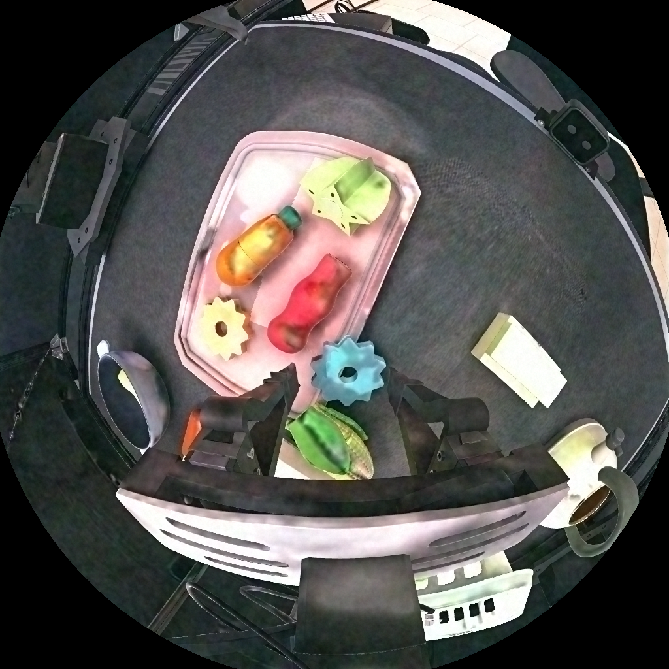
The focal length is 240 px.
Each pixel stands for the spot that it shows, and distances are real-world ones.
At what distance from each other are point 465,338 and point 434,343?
24 mm

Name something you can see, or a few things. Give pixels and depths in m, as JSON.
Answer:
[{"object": "white rounded container", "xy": [573, 455], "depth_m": 0.115}, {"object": "orange toy carrot", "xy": [253, 259], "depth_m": 0.144}, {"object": "pale yellow block", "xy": [535, 364], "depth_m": 0.116}, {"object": "red wavy toy", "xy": [289, 337], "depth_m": 0.150}]

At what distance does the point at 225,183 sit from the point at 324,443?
21.4cm

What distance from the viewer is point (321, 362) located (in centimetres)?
16.0

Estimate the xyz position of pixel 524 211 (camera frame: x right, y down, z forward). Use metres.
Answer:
(0.143, -0.093, 0.124)

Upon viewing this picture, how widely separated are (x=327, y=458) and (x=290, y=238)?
148 mm

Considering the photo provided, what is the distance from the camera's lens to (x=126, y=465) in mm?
301

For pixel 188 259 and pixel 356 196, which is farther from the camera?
pixel 188 259

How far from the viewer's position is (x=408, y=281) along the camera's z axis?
156mm

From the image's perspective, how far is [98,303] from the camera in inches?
9.63

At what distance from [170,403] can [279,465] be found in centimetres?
16.3

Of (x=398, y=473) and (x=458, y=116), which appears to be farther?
(x=398, y=473)

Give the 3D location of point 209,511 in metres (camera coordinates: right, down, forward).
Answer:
(-0.028, 0.040, 0.038)

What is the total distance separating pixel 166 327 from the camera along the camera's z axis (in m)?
0.211

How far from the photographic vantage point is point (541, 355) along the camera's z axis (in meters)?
0.114

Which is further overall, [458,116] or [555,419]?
[555,419]

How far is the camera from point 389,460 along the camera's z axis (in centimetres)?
18.7

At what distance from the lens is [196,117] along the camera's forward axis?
0.517 ft
